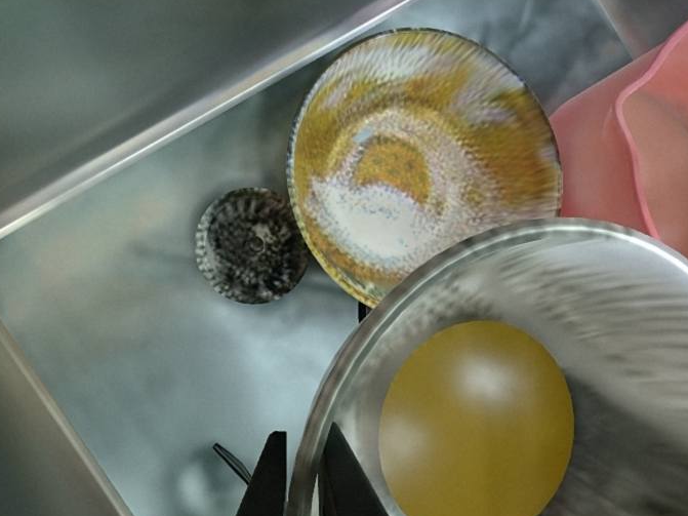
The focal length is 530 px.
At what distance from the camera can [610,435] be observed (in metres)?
0.155

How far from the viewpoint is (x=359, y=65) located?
12.69 inches

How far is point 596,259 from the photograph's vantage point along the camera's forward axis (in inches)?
4.87

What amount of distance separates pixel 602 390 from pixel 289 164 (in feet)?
0.607

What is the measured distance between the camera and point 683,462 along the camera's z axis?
5.61 inches

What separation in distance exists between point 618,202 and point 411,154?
12.7 cm

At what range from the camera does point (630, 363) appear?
14.7 cm

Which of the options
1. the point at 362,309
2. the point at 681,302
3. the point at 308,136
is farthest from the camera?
the point at 362,309

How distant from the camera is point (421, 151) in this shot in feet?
1.212

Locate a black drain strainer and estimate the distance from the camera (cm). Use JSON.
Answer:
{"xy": [251, 230], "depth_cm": 32.6}

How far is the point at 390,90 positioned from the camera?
35.3 centimetres

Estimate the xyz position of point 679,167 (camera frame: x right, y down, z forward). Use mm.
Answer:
(249, -68, 422)

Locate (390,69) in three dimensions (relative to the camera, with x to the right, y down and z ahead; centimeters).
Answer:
(2.9, -12.1, 34.0)

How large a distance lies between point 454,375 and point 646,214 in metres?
0.194

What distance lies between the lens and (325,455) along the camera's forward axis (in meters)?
0.090

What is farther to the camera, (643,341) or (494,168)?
(494,168)

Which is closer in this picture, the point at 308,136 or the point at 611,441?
the point at 611,441
